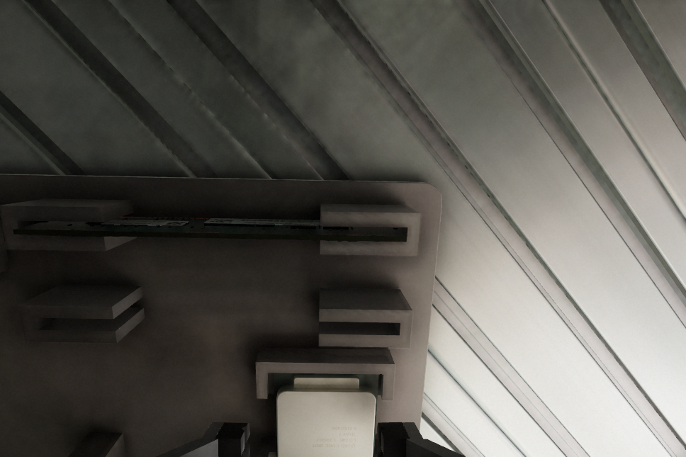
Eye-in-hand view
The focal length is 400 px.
Q: To reach the surface at (361, 266), how far do I go left or right, up or down, forward or back?
A: I'd say 20 millimetres to the right, 70 millimetres up and 9 millimetres forward.
Q: Would moving the gripper 30 millimetres in its pointing direction leave it still before the surface at (196, 315)?
A: no
Q: How far is the surface at (123, 265) beyond where the jaws currently end, along the gripper axis?
A: Estimated 9 millimetres.
Q: Which horizontal and vertical shift centers the end effector on the surface at (196, 315)?
A: 51 millimetres to the left and 49 millimetres up to line up with the surface at (196, 315).
Q: Across and up/down, how far is the surface at (123, 265) from where the TCP is pointing?
A: You'd go 80 millimetres to the left and 71 millimetres up.
